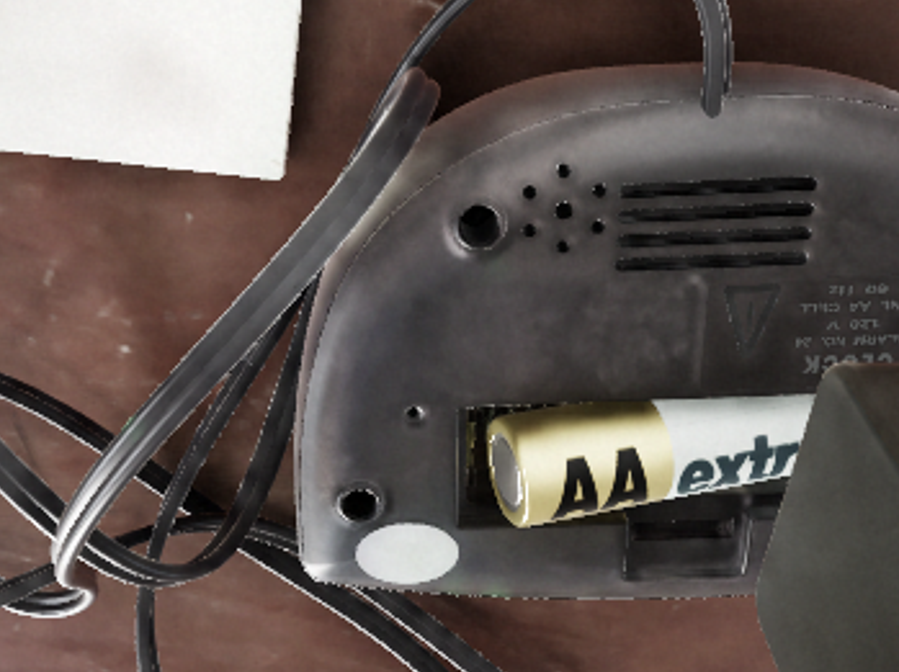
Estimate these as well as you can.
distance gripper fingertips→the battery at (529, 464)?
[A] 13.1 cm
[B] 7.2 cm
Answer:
[B]
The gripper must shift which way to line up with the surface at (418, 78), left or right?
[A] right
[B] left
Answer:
[A]
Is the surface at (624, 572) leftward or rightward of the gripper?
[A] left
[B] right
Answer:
[B]
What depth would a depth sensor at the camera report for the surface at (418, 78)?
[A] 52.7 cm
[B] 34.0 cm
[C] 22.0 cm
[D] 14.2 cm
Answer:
[D]
